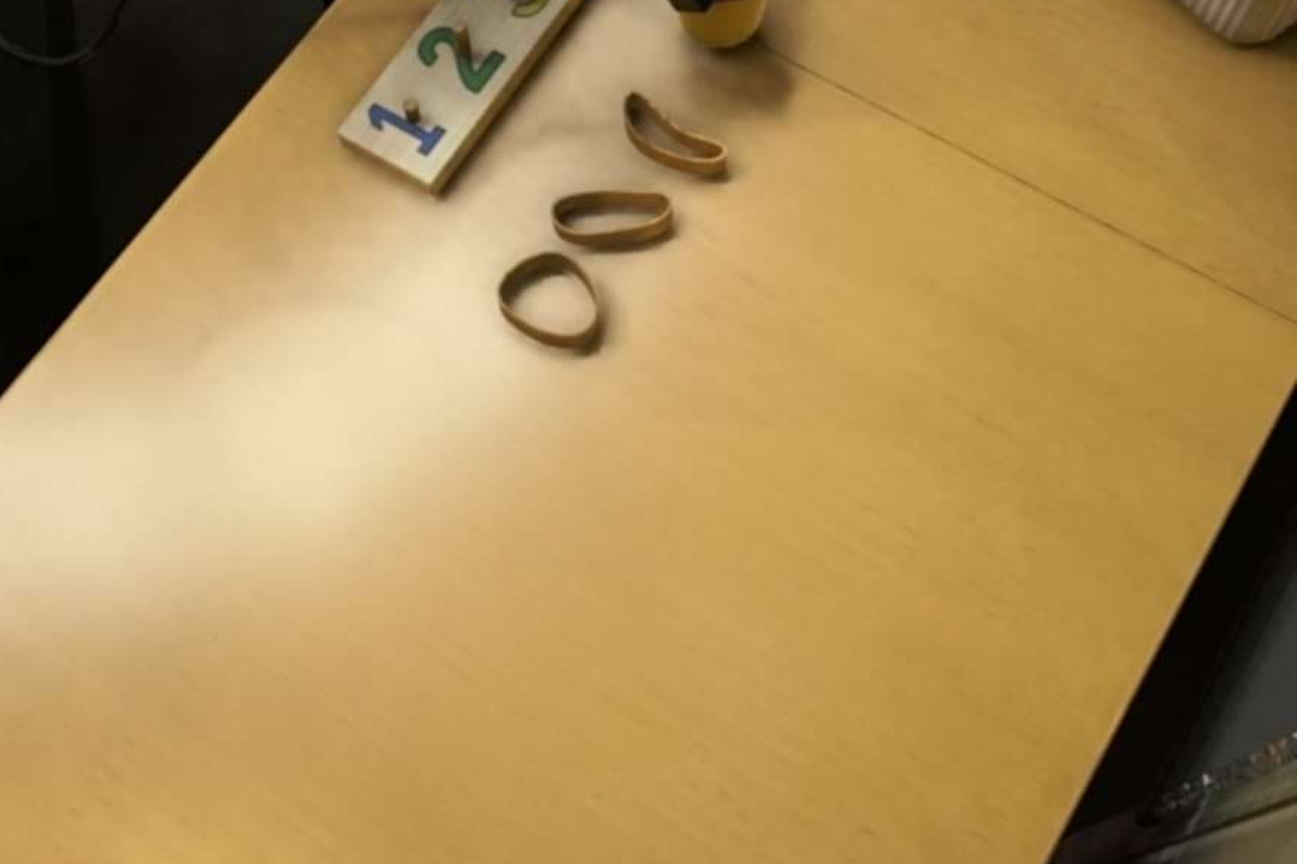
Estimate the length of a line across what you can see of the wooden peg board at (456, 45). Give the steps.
Actual size ≈ 5.4 cm
Edge pixels: (424, 22), (514, 89)
Apparent size = sqrt((514 - 424)^2 + (89 - 22)^2) = 112 px
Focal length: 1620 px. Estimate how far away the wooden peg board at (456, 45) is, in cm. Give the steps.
Distance from the camera = focal length * actual size / apparent size = 1620 * 5.4 / 112 = 78.1 cm
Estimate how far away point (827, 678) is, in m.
0.631
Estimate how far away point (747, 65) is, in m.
0.754
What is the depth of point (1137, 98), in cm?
73.1
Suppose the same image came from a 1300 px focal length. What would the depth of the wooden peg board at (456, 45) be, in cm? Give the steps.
Distance from the camera = focal length * actual size / apparent size = 1300 * 5.4 / 112 = 62.7 cm
